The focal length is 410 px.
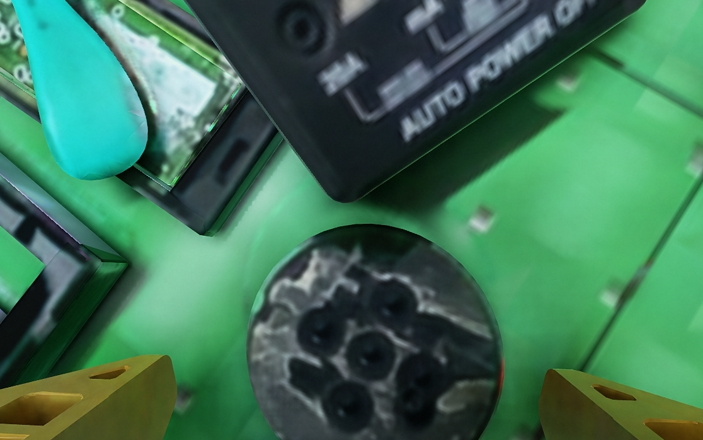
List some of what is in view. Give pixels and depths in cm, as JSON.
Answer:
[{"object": "black open casing", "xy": [85, 265], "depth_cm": 10.6}]

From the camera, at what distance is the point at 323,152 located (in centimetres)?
8.7

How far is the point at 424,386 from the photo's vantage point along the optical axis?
0.365 feet

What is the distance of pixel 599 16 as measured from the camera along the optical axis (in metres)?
0.092

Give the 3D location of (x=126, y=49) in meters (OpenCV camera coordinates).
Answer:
(-0.068, -0.051, 0.120)

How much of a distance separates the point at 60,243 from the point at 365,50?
0.093 m

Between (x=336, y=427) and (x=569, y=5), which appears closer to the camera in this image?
(x=569, y=5)

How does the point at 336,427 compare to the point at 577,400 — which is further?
the point at 336,427

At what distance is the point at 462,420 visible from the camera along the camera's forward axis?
0.110 meters

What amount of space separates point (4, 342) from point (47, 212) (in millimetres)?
35

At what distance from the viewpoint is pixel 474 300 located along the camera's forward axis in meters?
0.113

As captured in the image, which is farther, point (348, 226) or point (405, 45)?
point (348, 226)

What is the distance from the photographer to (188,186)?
11.3 centimetres

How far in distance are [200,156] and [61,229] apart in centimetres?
4.1

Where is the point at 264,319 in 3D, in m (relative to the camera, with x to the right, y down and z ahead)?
(-0.024, 0.028, 0.114)

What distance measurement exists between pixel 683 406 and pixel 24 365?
0.479ft

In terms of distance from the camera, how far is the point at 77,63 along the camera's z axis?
0.349ft

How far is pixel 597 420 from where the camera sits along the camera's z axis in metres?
0.074
